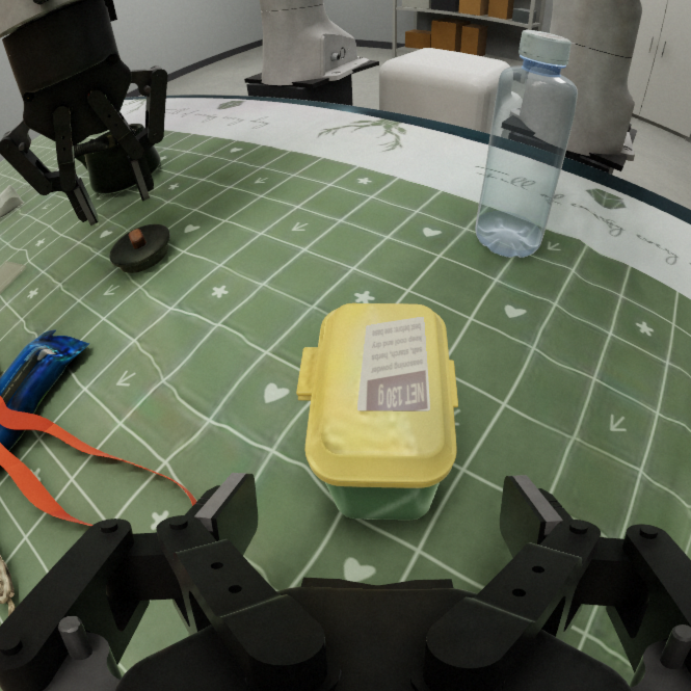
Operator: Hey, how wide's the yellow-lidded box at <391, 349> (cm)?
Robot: Approximately 6 centimeters.
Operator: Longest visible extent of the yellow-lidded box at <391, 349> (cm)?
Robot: I make the yellow-lidded box at <391, 349> about 10 centimeters.
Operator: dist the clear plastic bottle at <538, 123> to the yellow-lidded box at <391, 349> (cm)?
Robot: roughly 19 centimeters
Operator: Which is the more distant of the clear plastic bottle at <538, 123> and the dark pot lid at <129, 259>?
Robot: That would be the dark pot lid.
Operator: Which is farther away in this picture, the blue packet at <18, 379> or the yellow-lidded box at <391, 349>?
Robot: My answer is the blue packet.
